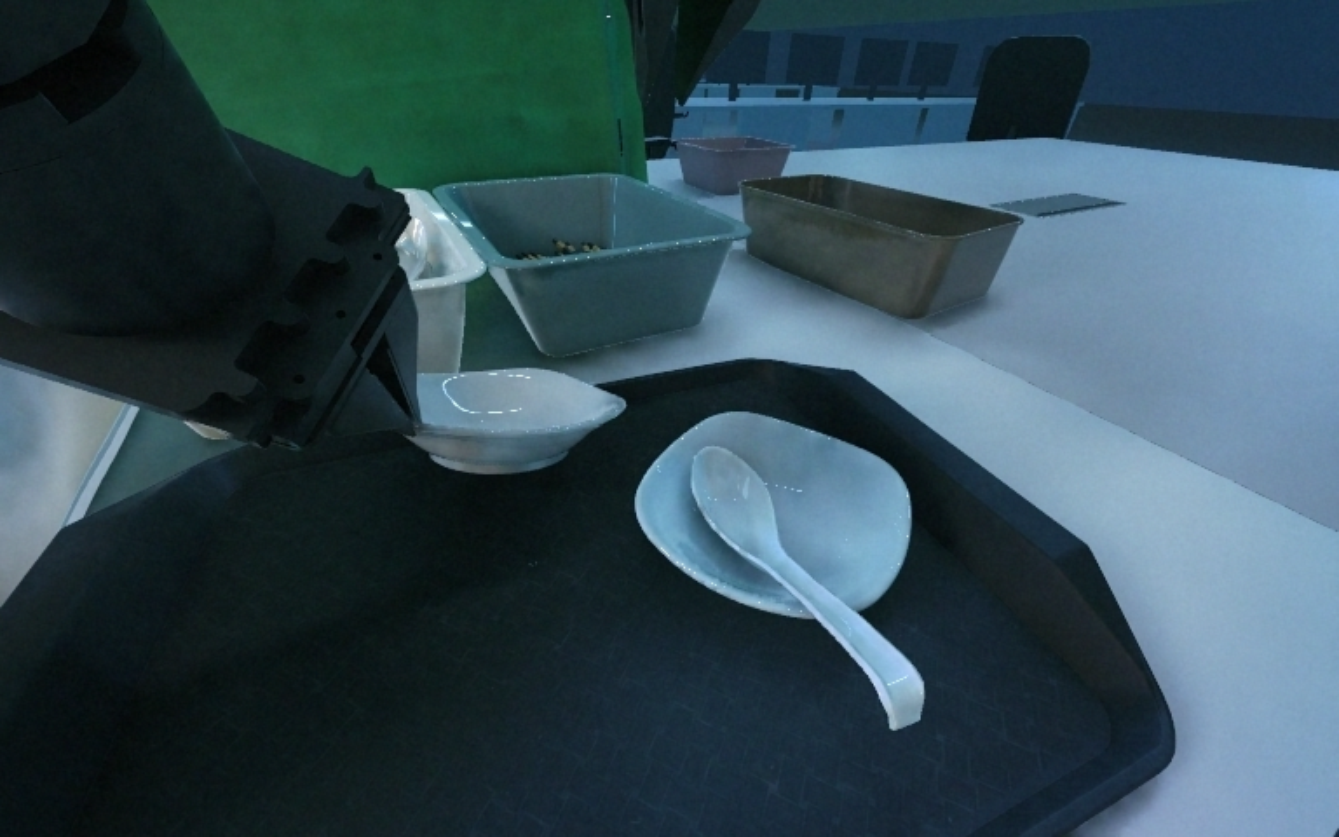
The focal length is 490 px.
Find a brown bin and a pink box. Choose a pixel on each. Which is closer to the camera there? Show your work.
Brown bin: at (879, 253), depth ≈ 49.9 cm
Pink box: at (726, 159), depth ≈ 92.9 cm
Compare the depths: 49.9 < 92.9
Closer to the camera: brown bin
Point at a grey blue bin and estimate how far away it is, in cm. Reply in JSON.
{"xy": [632, 293], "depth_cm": 41.2}
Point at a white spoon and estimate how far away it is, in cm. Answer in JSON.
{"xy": [752, 518], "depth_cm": 25.7}
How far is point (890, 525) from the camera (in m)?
0.237
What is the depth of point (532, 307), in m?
0.380
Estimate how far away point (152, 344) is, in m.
0.110
